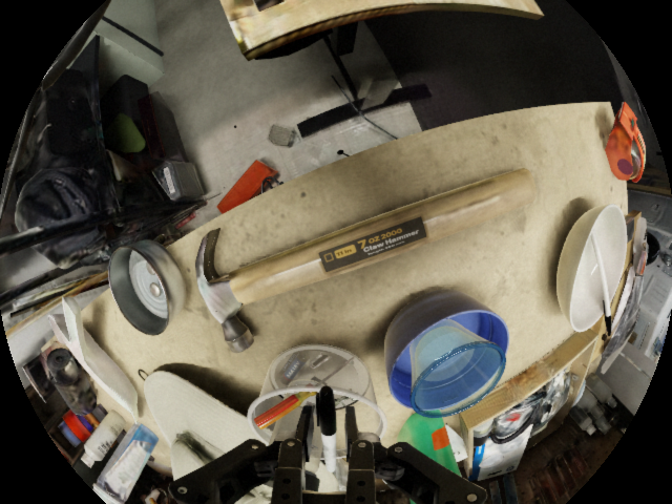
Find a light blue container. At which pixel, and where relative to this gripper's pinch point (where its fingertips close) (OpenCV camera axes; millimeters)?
(449,375), offset (110, -1, 42)

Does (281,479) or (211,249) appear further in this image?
(211,249)

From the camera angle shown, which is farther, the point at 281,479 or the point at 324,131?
the point at 324,131

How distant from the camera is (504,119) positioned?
145 millimetres

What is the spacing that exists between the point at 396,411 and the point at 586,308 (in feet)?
0.896

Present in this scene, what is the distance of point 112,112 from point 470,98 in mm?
1896

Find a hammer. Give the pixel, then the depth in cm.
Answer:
(420,228), 14.8 cm

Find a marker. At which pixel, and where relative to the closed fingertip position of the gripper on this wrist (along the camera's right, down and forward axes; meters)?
(322,406), offset (-0.004, -0.016, -0.009)

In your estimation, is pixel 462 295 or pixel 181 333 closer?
pixel 462 295

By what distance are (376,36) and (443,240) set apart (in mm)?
1275

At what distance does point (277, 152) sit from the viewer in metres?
1.006

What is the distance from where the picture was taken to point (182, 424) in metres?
0.204

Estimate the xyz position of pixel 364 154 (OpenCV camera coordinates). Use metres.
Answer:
(0.021, -0.070, 0.158)

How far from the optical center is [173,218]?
1.060 metres

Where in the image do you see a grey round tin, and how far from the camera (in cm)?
(172, 297), 16.3 cm

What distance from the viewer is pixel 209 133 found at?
0.960 metres

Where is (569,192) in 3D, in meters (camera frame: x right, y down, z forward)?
(0.253, -0.064, 0.158)

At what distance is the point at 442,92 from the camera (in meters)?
0.916

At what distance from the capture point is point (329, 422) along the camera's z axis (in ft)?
0.427

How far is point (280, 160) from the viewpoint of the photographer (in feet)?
3.335

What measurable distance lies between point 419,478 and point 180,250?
0.765 feet
